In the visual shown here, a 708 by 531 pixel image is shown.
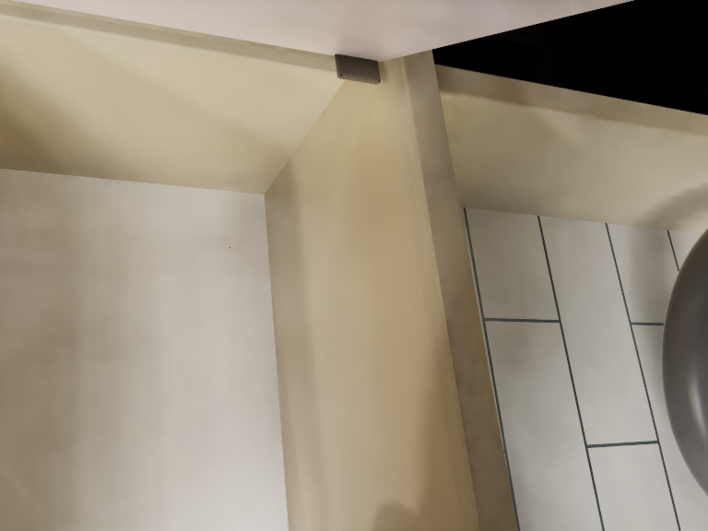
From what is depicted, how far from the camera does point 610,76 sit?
126.3 centimetres

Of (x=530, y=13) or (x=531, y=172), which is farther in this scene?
(x=531, y=172)

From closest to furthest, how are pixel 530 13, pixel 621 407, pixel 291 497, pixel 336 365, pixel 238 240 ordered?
pixel 530 13 < pixel 336 365 < pixel 291 497 < pixel 238 240 < pixel 621 407

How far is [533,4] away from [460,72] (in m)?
0.112

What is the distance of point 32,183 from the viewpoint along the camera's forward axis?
24.5 cm

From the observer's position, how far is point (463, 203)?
0.305 metres

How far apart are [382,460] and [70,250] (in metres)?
0.122

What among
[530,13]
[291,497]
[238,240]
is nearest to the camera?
[530,13]

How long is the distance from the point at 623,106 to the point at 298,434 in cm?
15.3

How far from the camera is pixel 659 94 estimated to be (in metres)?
1.168

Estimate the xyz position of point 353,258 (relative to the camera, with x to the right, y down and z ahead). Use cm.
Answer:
(0.0, -0.2, 20.7)

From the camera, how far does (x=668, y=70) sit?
1.154 meters

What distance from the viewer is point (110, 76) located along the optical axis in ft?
0.673

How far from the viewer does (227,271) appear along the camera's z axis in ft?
0.861

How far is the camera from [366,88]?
0.205 meters

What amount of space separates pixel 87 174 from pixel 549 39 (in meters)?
1.295

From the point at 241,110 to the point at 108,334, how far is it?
0.262 ft

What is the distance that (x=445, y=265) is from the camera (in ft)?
0.555

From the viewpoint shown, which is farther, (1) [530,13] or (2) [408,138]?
(2) [408,138]

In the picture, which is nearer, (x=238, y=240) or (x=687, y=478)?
(x=238, y=240)

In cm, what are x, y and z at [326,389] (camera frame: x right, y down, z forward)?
(-0.8, 3.5, 21.9)

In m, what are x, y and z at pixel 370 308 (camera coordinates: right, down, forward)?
(0.004, 0.011, 0.196)

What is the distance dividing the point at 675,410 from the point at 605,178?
3.56 inches
